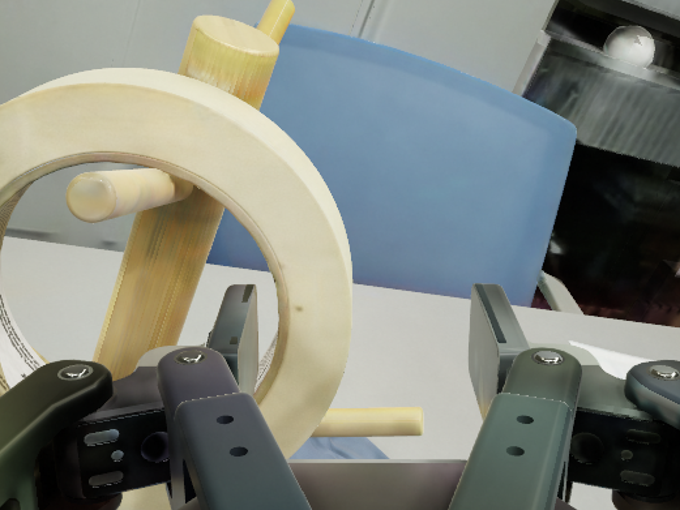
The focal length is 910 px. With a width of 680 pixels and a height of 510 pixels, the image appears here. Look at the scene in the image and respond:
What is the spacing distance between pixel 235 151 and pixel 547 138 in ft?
3.363

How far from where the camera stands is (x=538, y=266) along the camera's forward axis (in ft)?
3.924

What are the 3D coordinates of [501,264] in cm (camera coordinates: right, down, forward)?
(21.4, 1.2, 119.7)

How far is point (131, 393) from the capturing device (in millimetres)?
156

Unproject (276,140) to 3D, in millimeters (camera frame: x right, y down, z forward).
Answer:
(-15, -27, 215)

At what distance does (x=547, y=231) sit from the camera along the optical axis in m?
1.192

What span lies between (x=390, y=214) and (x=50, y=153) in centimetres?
98.2

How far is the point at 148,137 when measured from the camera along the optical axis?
0.206 m

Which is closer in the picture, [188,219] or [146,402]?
[146,402]

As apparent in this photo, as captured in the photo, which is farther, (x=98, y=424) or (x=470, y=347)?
(x=470, y=347)

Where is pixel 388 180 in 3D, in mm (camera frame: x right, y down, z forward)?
(62, -96, 1171)

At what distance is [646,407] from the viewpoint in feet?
0.482

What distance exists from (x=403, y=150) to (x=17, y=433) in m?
1.053

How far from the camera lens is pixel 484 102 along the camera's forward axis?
1.168 metres

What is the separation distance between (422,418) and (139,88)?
13.4 centimetres

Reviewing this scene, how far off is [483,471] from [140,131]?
12.3 centimetres

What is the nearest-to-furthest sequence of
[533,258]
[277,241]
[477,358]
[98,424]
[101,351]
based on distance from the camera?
[98,424], [477,358], [277,241], [101,351], [533,258]

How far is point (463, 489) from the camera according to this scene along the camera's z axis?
11.3 cm

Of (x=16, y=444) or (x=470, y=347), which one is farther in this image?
(x=470, y=347)

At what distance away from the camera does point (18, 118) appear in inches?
8.06

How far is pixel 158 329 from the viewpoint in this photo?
0.857 ft

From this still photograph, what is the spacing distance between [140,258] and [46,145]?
0.053 m

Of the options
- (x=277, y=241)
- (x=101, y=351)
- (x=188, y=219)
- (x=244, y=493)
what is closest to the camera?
(x=244, y=493)
